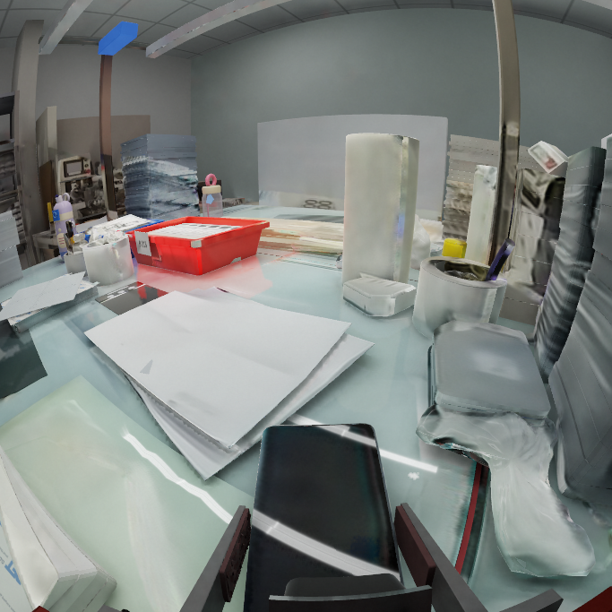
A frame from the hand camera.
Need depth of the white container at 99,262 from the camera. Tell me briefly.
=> Approximately 20.3 inches.
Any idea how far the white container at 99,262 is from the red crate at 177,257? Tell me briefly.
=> 6.7 inches or so.
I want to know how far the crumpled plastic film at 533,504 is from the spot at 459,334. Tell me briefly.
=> About 7.7 inches apart.
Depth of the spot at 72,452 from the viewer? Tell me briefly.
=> Roughly 7.4 inches.
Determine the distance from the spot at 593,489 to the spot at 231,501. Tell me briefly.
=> Straight line: 10.5 inches.
